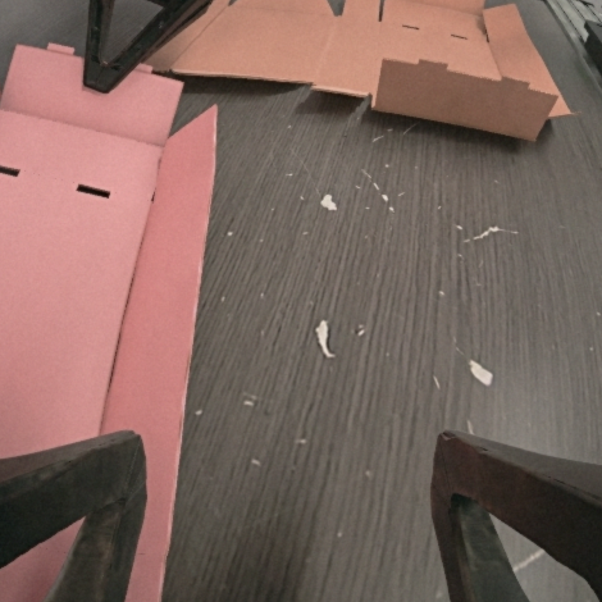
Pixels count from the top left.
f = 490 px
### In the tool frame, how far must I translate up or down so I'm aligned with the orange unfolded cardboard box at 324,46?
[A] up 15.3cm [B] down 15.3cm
[A]

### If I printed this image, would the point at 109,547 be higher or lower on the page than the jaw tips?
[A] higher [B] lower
[B]

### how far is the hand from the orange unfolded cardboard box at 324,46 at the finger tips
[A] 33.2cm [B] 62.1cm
[A]

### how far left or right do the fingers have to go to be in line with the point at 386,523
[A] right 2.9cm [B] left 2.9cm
[A]

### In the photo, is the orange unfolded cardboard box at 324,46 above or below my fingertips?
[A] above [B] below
[A]

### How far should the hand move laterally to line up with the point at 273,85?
Left 1.4cm

